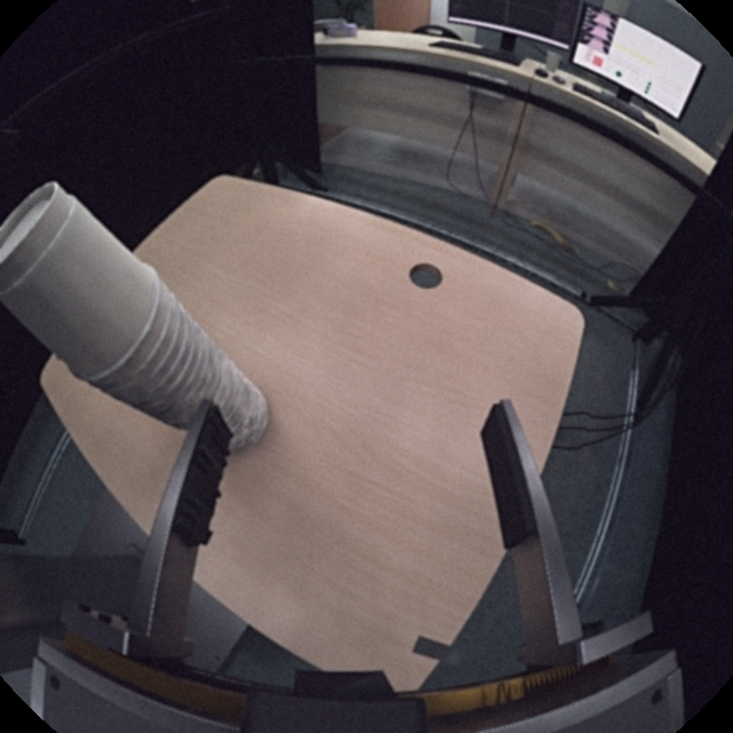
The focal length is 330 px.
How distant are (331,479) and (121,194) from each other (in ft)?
5.176

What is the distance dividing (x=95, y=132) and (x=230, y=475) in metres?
1.514

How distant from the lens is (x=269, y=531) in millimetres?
325

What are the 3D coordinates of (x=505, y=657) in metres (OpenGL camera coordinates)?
(0.484, -1.015, -0.758)

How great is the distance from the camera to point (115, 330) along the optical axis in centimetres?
14.1

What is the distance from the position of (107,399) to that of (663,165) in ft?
4.850

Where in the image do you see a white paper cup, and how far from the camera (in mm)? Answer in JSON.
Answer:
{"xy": [44, 234], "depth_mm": 86}

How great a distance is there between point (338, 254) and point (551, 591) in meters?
0.490

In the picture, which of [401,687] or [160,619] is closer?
[160,619]

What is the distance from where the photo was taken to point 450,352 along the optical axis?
1.345 feet

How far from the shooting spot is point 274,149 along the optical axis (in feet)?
4.728

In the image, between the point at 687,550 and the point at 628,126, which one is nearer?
the point at 687,550

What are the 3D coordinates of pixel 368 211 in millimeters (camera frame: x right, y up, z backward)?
(9, 803, -1582)

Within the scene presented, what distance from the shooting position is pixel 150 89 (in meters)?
0.866

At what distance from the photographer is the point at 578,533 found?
930 millimetres

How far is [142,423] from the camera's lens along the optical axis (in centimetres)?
38.0

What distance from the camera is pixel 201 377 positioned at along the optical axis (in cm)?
23.0

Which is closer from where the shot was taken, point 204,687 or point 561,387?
point 204,687
